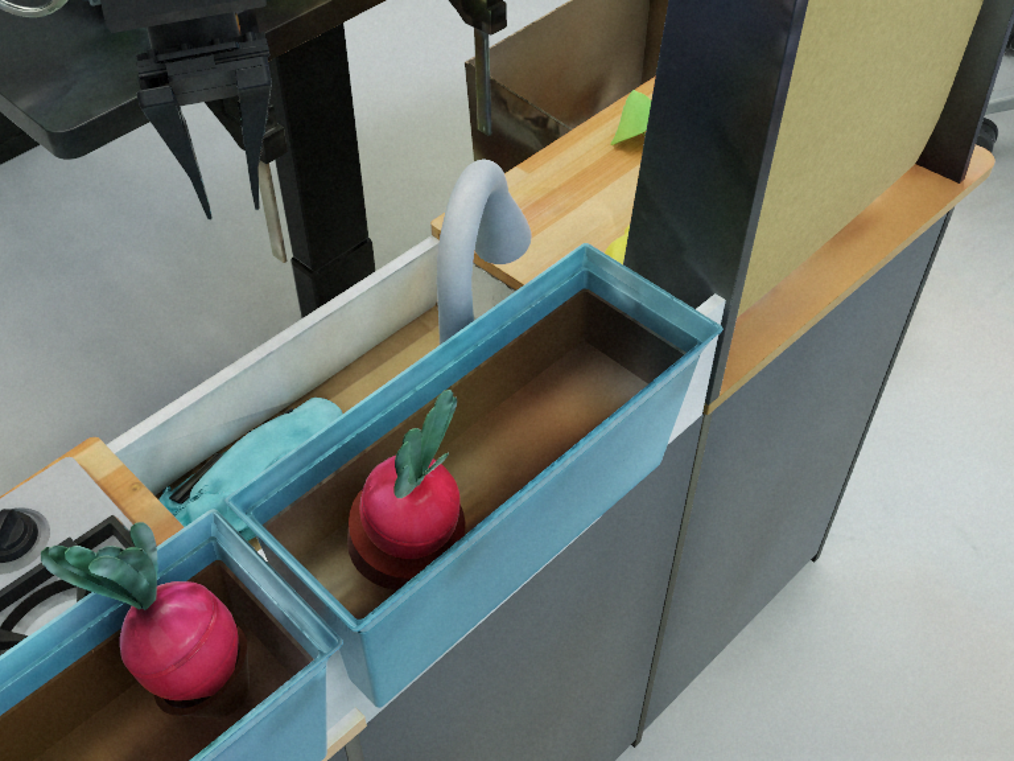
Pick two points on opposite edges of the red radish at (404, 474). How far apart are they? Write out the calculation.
Real size ≈ 4.0 cm
Edges: (368, 476), (449, 473)
Size in pixels = √((449 − 368)² + (476 − 473)²) = 81 px
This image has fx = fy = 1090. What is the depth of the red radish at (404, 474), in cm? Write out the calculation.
Depth = focal length × real size ÷ size in pixels = 1090 × 4.0 ÷ 81 = 53.8 cm
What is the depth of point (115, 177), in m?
1.943
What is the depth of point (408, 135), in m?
1.978
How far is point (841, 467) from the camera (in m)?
1.161
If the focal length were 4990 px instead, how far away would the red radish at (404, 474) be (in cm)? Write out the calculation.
Depth = focal length × real size ÷ size in pixels = 4990 × 4.0 ÷ 81 = 246.4 cm
